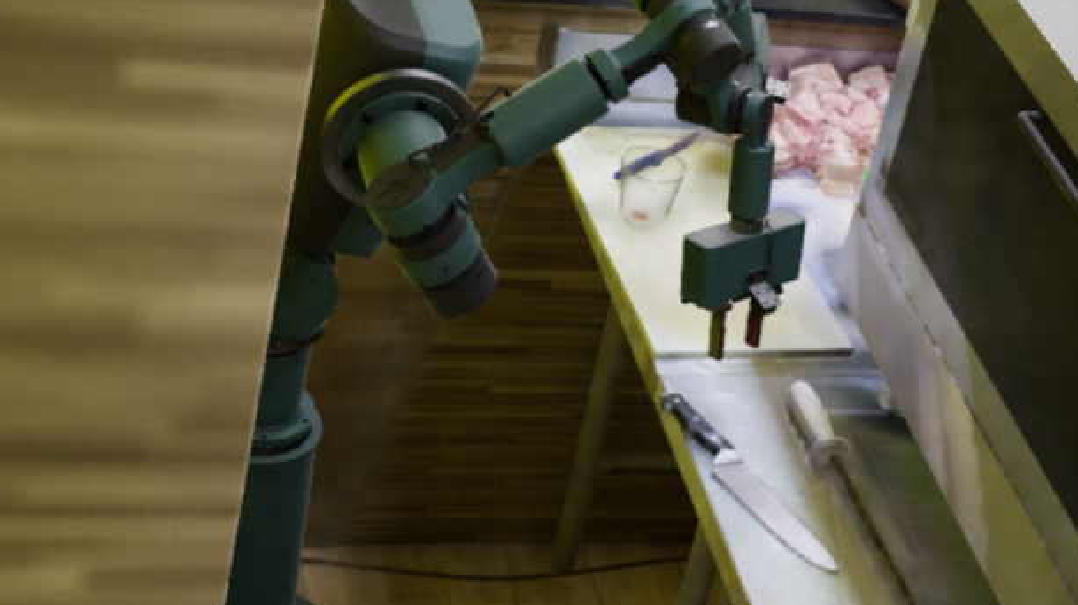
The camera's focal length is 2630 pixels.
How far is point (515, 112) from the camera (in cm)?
256.4
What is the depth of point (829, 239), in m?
3.530
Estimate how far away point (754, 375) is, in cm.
320.4
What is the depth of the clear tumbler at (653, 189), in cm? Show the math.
Real span ≈ 10.7 cm
Edges: (653, 146), (653, 227)
Span in the image = 227 - 146 = 81 px
Depth = focal length × real span / span in the image = 2630 × 10.7 / 81 = 347.4 cm
